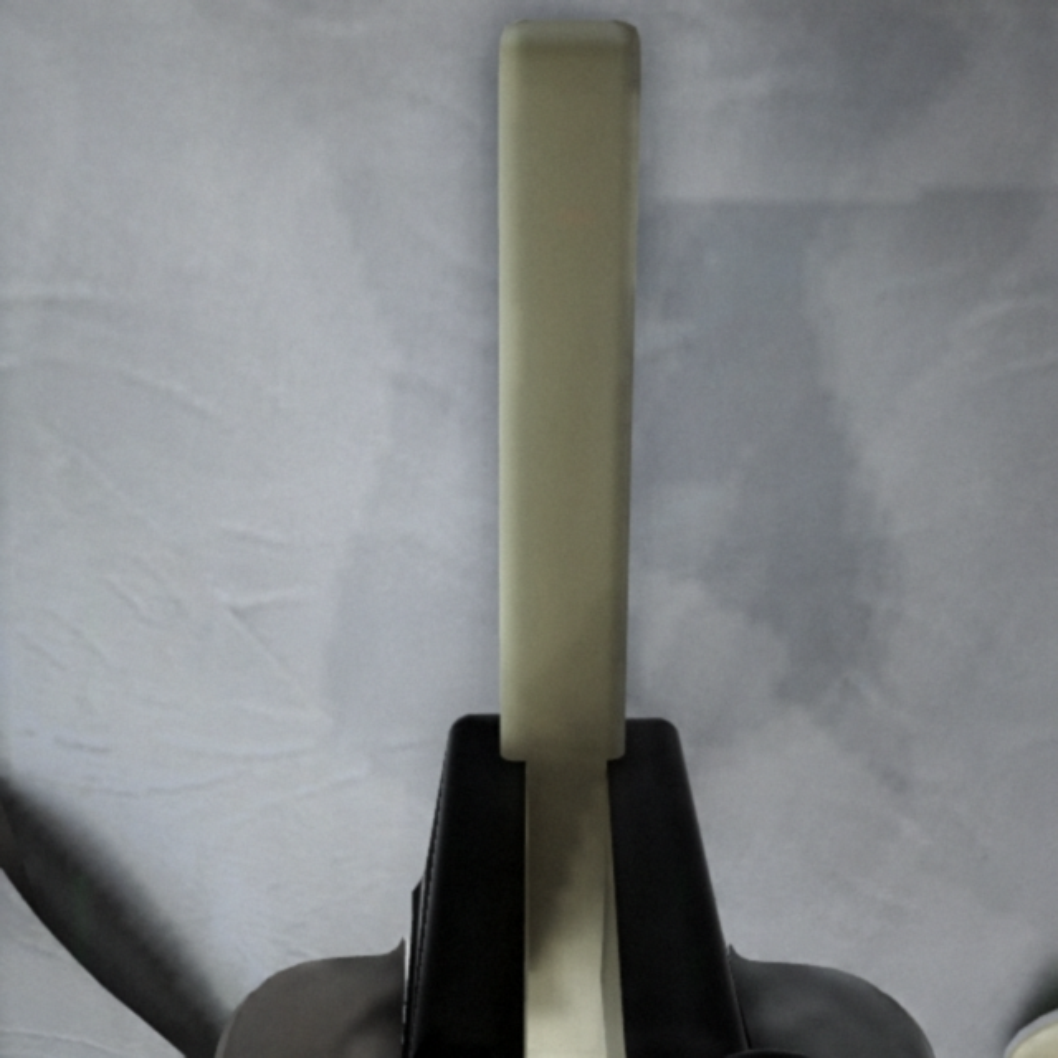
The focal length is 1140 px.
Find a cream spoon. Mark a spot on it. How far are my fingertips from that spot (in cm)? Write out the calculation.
Where the fingertips would meet: pixel (559, 795), depth: about 10.4 cm
Cream spoon: pixel (549, 328), depth: about 8.5 cm
Ahead = object depth - fingertip depth = 8.5 - 10.4 = -1.9 cm
Right of the fingertips: about -0.1 cm
Down from the fingertips: about -3.9 cm
Straight-line distance = sqrt(ahead^2 + right^2 + down^2) = sqrt((-1.9)^2 + (-0.1)^2 + (-3.9)^2) = 4.3 cm
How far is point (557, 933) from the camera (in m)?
0.10
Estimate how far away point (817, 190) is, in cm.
10.6
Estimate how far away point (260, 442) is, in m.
0.12
